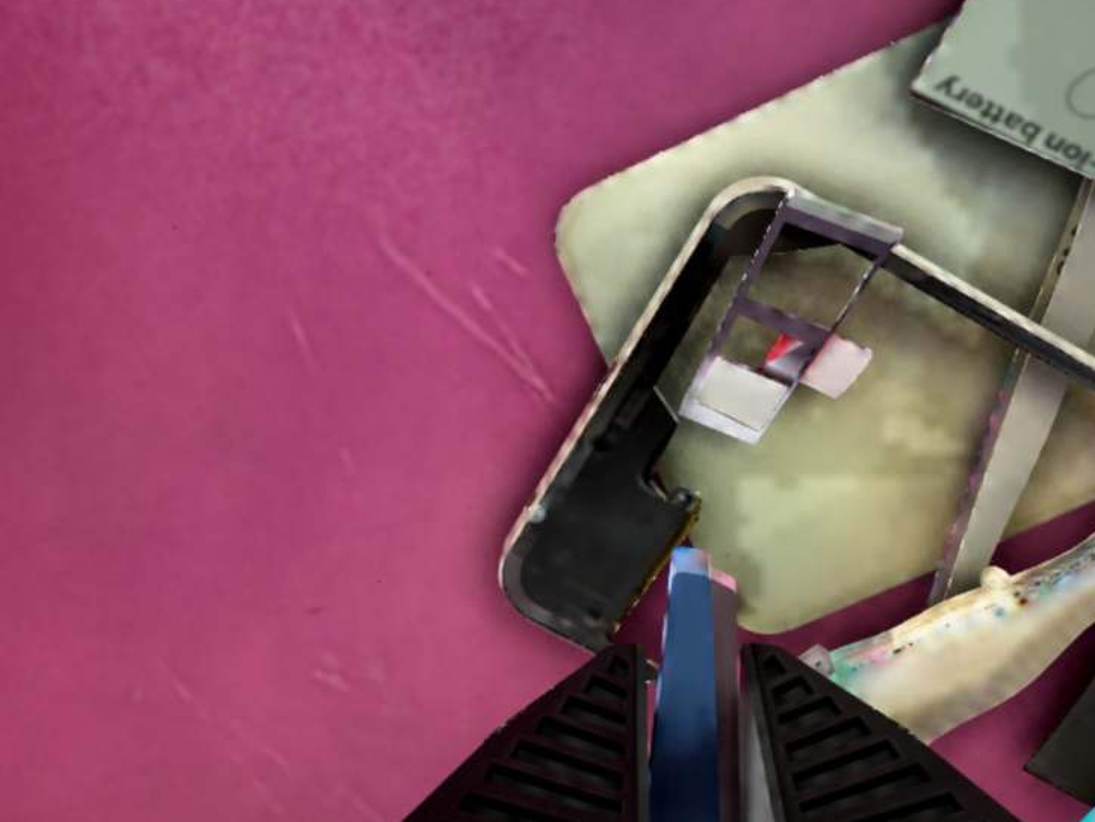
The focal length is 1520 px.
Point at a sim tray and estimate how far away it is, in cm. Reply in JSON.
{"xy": [720, 385], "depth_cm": 21.8}
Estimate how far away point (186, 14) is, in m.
0.208
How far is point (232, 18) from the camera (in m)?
0.209
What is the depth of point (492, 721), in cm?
24.0
